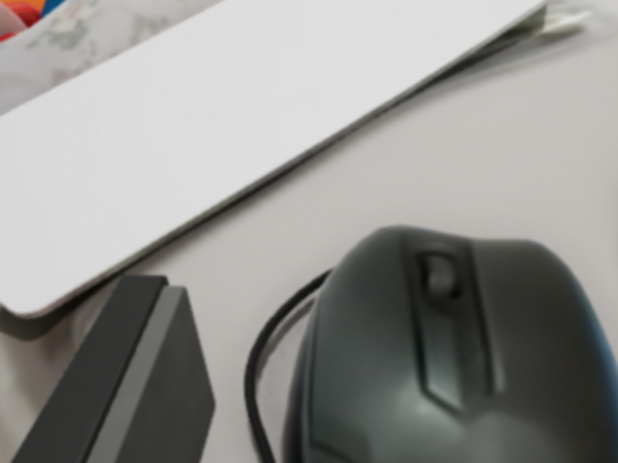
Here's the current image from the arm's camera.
Input: please estimate depth for pixel 69,260
Output: roughly 0.198 metres
Input: For this image, determine the depth of the flat white panel @ 124,129.
Output: roughly 0.228 metres
Input: Tell me how far it is between pixel 419,307 and pixel 506,322.
Output: roughly 0.017 metres
Input: What's the 3D distance the flat white panel @ 124,129 to pixel 321,157?
Output: roughly 0.065 metres
Input: Pixel 179,372 is how far from the camera?
Output: roughly 0.096 metres
